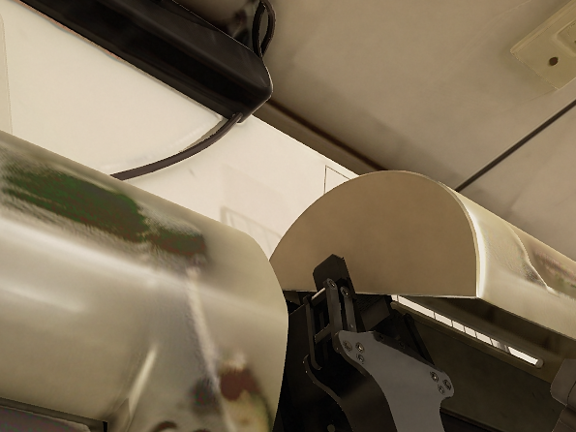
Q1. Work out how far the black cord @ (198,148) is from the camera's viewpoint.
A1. 788 mm

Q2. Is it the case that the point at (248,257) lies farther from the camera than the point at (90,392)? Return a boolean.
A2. true

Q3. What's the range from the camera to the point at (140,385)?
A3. 473 mm

